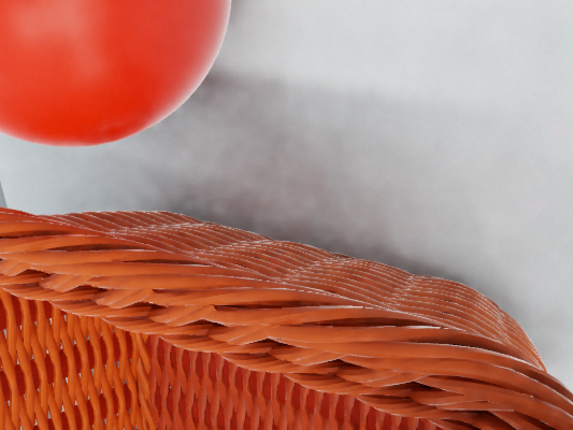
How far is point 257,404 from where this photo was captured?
0.295 m

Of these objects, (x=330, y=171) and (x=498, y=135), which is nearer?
(x=498, y=135)

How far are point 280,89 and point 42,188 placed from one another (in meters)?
0.114

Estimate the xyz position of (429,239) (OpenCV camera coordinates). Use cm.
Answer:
(4.3, 0.7, 24.0)

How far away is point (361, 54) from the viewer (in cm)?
22.5

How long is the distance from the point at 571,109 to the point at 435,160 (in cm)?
4.0

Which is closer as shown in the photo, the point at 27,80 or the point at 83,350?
the point at 27,80

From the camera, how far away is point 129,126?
20.2 centimetres

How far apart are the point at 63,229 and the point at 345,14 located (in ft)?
0.316

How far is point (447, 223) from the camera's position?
0.772 ft

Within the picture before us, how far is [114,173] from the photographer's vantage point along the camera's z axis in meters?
0.286

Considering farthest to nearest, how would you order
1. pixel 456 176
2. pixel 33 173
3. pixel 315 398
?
pixel 33 173
pixel 315 398
pixel 456 176

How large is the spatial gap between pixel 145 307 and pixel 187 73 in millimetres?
58

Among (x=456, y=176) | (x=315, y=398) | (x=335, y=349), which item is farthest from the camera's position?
(x=315, y=398)

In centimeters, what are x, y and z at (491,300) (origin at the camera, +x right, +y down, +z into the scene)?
(6.1, 2.5, 23.7)

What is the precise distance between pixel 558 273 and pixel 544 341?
0.024 meters

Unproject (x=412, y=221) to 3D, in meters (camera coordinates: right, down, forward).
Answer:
(0.038, 0.002, 0.240)

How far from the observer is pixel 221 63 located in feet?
0.810

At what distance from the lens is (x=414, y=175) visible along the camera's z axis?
0.767ft

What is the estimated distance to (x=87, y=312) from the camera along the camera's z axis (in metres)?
0.186

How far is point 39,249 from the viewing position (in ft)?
0.609

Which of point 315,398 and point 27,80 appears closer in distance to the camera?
point 27,80

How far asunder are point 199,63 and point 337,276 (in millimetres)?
65
